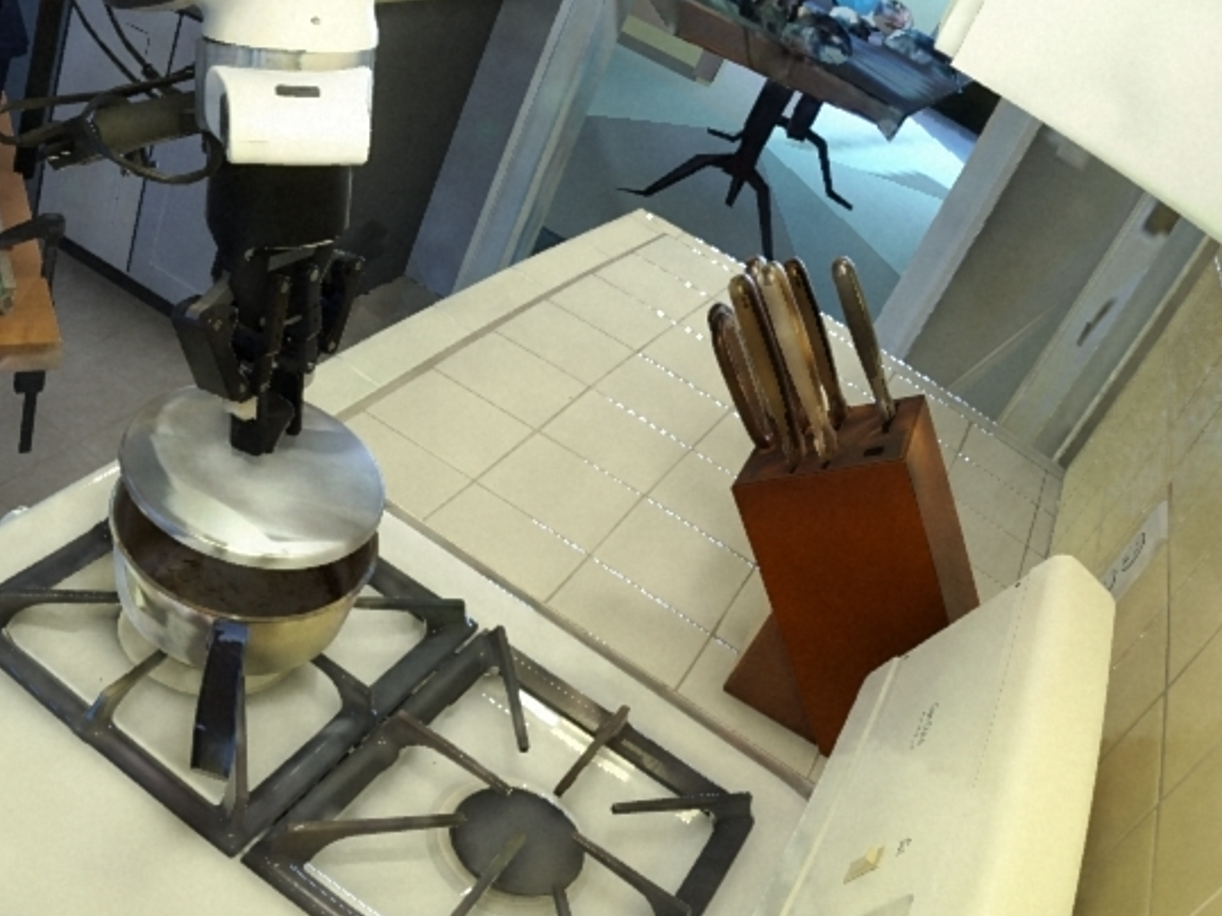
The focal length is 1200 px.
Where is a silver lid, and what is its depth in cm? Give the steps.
Location: (338, 493)
Opposite edges: (120, 467), (385, 490)
Span in the image = sqrt((385 - 120)**2 + (490 - 467)**2) = 266 px
True span ~ 15.6 cm
Distance from the camera = focal length * true span / span in the image = 1200 * 15.6 / 266 = 70.4 cm
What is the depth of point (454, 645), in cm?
79.3
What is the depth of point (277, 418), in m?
0.649
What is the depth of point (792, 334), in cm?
69.9
